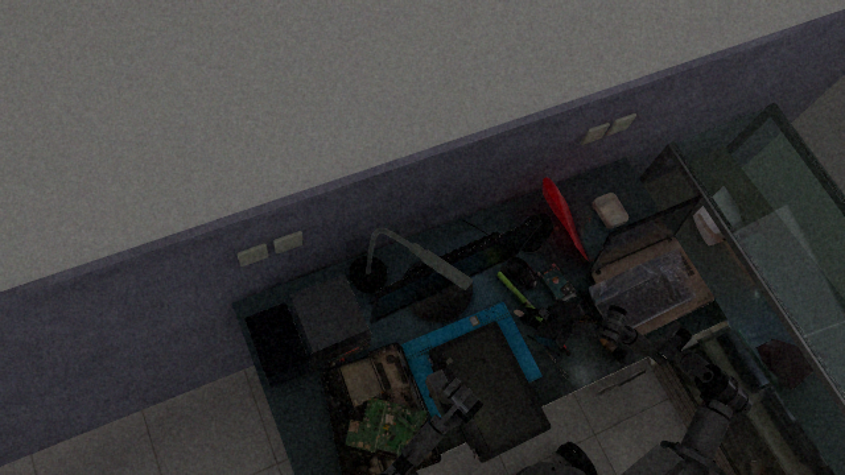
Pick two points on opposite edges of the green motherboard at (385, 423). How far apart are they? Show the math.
Actual size ≈ 15.0 cm
Edges: (372, 452), (395, 403)
Apparent size = sqrt((395 - 372)^2 + (452 - 403)^2) = 54 px
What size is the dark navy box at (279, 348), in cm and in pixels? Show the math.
Actual size ≈ 21.6 cm
Edges: (264, 310), (291, 379)
Apparent size = sqrt((291 - 264)^2 + (379 - 310)^2) = 74 px
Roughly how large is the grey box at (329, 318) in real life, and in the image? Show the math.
Actual size ≈ 23.3 cm
Edges: (317, 285), (345, 358)
Apparent size = sqrt((345 - 317)^2 + (358 - 285)^2) = 78 px
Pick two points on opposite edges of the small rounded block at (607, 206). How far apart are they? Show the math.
Actual size ≈ 11.7 cm
Edges: (601, 196), (619, 225)
Apparent size = sqrt((619 - 601)^2 + (225 - 196)^2) = 34 px
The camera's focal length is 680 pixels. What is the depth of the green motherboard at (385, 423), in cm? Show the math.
Depth = focal length * actual size / apparent size = 680 * 15.0 / 54 = 188.9 cm
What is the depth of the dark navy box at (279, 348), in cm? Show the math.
Depth = focal length * actual size / apparent size = 680 * 21.6 / 74 = 198.5 cm
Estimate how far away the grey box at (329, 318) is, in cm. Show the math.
Depth = focal length * actual size / apparent size = 680 * 23.3 / 78 = 203.1 cm
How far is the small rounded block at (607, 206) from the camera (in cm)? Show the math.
Depth = focal length * actual size / apparent size = 680 * 11.7 / 34 = 234.0 cm
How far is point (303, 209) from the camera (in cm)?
173.6
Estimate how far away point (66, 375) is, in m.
2.039
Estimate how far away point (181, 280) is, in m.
1.800
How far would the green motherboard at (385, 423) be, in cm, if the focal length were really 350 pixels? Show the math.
Depth = focal length * actual size / apparent size = 350 * 15.0 / 54 = 97.2 cm
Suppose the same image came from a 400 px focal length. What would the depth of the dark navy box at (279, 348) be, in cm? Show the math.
Depth = focal length * actual size / apparent size = 400 * 21.6 / 74 = 116.8 cm
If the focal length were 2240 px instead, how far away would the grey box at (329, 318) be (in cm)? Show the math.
Depth = focal length * actual size / apparent size = 2240 * 23.3 / 78 = 669.1 cm
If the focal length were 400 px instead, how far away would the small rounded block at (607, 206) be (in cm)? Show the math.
Depth = focal length * actual size / apparent size = 400 * 11.7 / 34 = 137.6 cm
